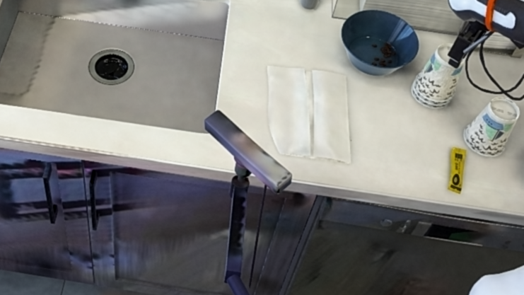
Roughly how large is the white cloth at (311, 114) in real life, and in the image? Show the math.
Real size ≈ 17.6 cm
Edge pixels: (268, 116), (347, 113)
Size in the image = √((347 - 268)² + (116 - 113)²) = 79 px
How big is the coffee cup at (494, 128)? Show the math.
Real size ≈ 13.2 cm
Edge pixels: (473, 150), (516, 105)
Size in the image = √((516 - 473)² + (150 - 105)²) = 62 px
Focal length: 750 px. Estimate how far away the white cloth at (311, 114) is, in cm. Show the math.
Depth = focal length × real size / size in the image = 750 × 17.6 / 79 = 167.1 cm
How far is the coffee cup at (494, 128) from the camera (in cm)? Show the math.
Depth = focal length × real size / size in the image = 750 × 13.2 / 62 = 159.7 cm
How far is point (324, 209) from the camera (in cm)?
159.6
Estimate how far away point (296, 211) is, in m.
1.670
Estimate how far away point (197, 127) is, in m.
1.812
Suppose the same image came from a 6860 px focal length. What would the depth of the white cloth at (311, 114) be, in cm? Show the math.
Depth = focal length × real size / size in the image = 6860 × 17.6 / 79 = 1528.3 cm
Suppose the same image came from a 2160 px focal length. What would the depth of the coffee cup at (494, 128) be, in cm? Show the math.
Depth = focal length × real size / size in the image = 2160 × 13.2 / 62 = 459.9 cm
